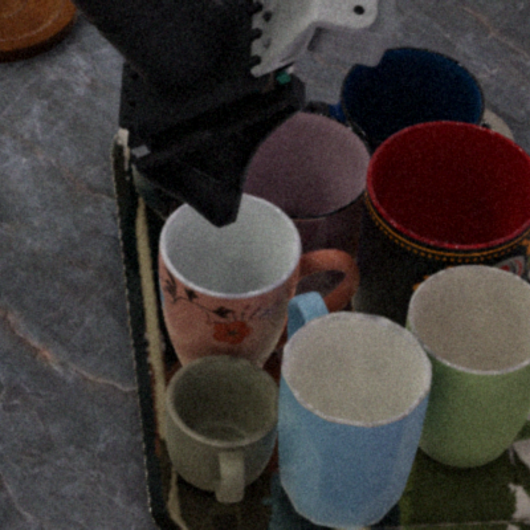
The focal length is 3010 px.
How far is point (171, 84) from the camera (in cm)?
156.4
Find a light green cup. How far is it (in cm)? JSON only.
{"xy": [498, 350], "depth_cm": 176.9}
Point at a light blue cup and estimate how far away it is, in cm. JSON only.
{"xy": [343, 433], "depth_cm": 164.2}
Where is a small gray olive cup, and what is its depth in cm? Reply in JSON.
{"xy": [206, 449], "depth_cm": 170.2}
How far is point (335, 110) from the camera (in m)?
1.843
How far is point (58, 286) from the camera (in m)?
1.845
